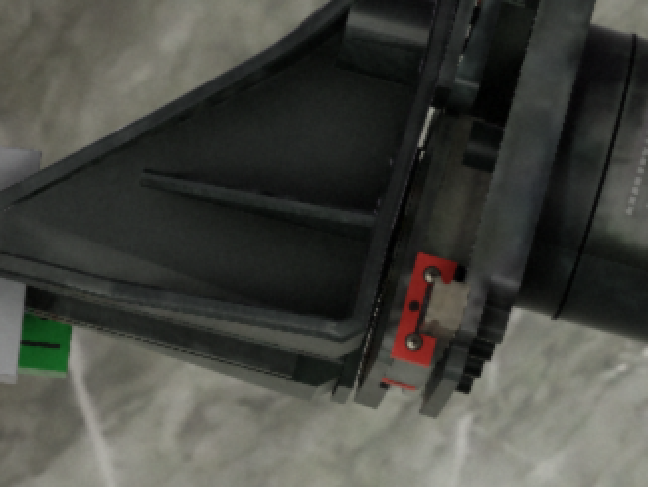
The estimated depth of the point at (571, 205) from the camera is one hundred thirteen centimetres.
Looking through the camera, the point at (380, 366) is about one hundred thirteen centimetres away.
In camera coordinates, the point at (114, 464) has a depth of one hundred thirty-eight centimetres.
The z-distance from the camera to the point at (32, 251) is one hundred thirteen centimetres.
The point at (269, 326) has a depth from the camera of one hundred twelve centimetres.
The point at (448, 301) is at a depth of one hundred twelve centimetres.
